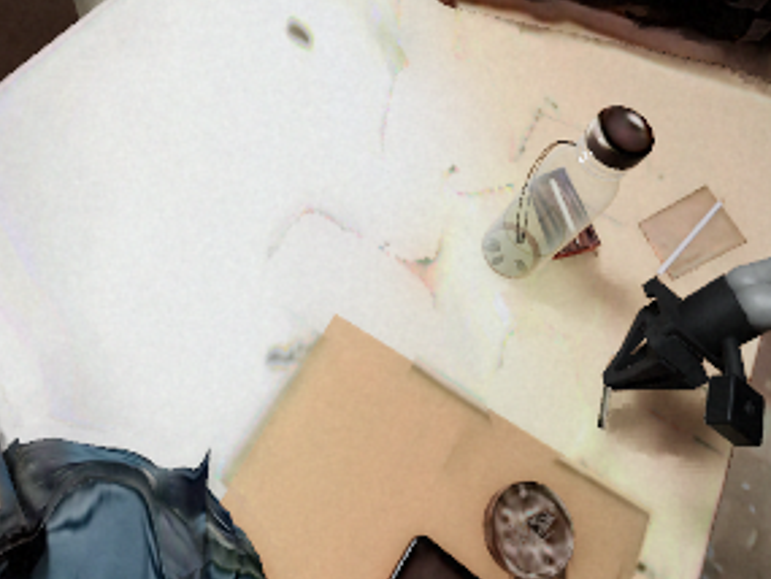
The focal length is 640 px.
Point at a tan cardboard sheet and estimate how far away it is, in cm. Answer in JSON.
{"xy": [377, 461], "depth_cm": 62.5}
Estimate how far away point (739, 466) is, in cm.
166.1
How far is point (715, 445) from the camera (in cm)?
70.5
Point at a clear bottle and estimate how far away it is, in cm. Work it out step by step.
Position in the image: (534, 215)
Opposite edges: (521, 189), (577, 235)
Apparent size = √((577 - 521)² + (235 - 189)²) = 72 px
True size ≈ 7.0 cm
Distance = focal length × true size / apparent size = 640 × 7.0 / 72 = 62.2 cm
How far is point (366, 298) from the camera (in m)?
0.702
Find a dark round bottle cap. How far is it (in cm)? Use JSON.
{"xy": [626, 147], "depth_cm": 52.6}
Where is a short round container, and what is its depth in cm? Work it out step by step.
Position in the image: (526, 510)
Opposite edges: (484, 531), (572, 531)
Apparent size = 572 - 484 = 88 px
True size ≈ 8.5 cm
Distance = focal length × true size / apparent size = 640 × 8.5 / 88 = 61.8 cm
